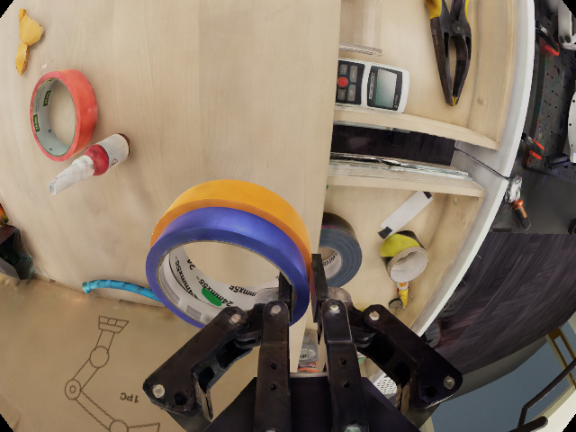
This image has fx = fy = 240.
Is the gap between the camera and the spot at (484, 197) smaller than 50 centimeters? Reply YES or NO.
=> YES
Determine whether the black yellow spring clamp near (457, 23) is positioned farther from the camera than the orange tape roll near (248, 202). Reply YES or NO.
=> YES
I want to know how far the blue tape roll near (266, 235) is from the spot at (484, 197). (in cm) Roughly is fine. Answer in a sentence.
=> The direct distance between the blue tape roll near (266, 235) and the spot at (484, 197) works out to 37 centimeters.
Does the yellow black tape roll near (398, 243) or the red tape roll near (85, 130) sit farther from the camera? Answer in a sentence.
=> Comparing how far the yellow black tape roll near (398, 243) and the red tape roll near (85, 130) are from the camera, the farther is the yellow black tape roll.
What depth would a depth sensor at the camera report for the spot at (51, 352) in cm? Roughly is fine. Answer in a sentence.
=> The image puts the spot at (51, 352) at a depth of 19 centimeters.
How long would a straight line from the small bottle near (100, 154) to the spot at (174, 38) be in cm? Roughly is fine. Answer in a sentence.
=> A string stretched from the small bottle near (100, 154) to the spot at (174, 38) would measure 11 centimeters.
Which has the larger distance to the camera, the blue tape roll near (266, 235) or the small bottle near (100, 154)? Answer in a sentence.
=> Depth comparison of the blue tape roll near (266, 235) and the small bottle near (100, 154): the farther is the small bottle.
